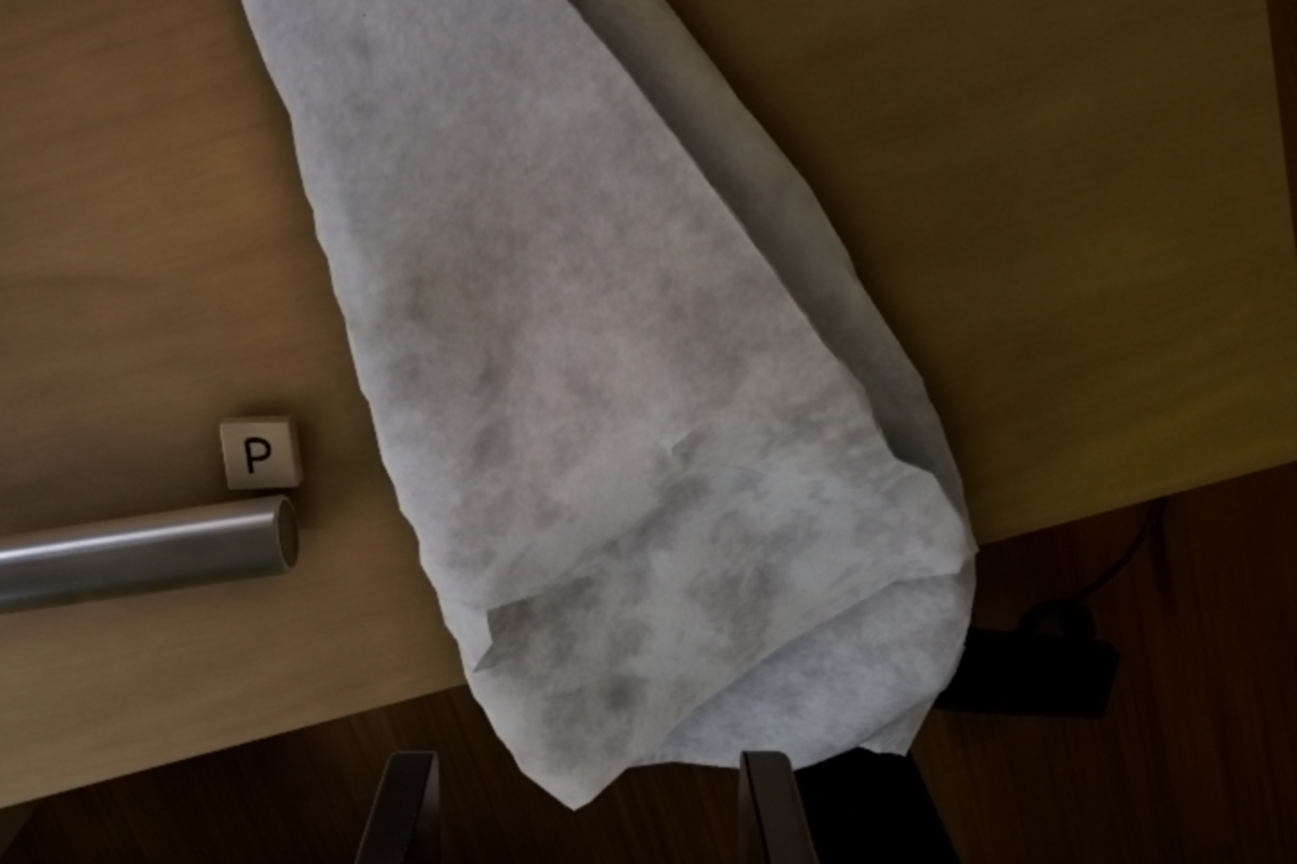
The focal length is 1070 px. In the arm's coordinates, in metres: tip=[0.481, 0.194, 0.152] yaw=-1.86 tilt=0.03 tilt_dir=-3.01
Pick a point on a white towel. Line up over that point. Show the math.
White towel: pixel (577, 407)
Going straight down, the gripper lands at: (592, 501)
Offset right in the image ≈ -0.003 m
Offset up in the image ≈ 0.025 m
Image right, in the arm's axes = (cos(yaw), sin(yaw)) = (cos(-1.86), sin(-1.86)) = (-0.285, -0.958)
Image up, in the arm's axes = (-sin(yaw), cos(yaw)) = (0.958, -0.285)
Move = offset right * image right + offset up * image up = -0.003 * (-0.285, -0.958) + 0.025 * (0.958, -0.285) = (0.025, -0.004) m
Goal = tip + move = (0.481, 0.194) + (0.025, -0.004) = (0.506, 0.190) m
Length of the move = sqrt(0.025^2 + (-0.004)^2) = 0.025 m
Lined up to begin with (within 0.02 m)? 0.025 >= 0.02, so no
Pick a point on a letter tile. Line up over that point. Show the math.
Letter tile: pixel (253, 440)
Going straight down, the gripper lands at: (592, 501)
Offset right in the image ≈ -0.091 m
Offset up in the image ≈ 0.005 m
Image right, in the arm's axes = (cos(yaw), sin(yaw)) = (cos(-1.86), sin(-1.86)) = (-0.285, -0.958)
Image up, in the arm's axes = (-sin(yaw), cos(yaw)) = (0.958, -0.285)
Move = offset right * image right + offset up * image up = -0.091 * (-0.285, -0.958) + 0.005 * (0.958, -0.285) = (0.031, 0.086) m
Goal = tip + move = (0.481, 0.194) + (0.031, 0.086) = (0.512, 0.280) m
Length of the move = sqrt(0.031^2 + 0.086^2) = 0.091 m
Lined up to begin with (within 0.02 m)? 0.091 >= 0.02, so no
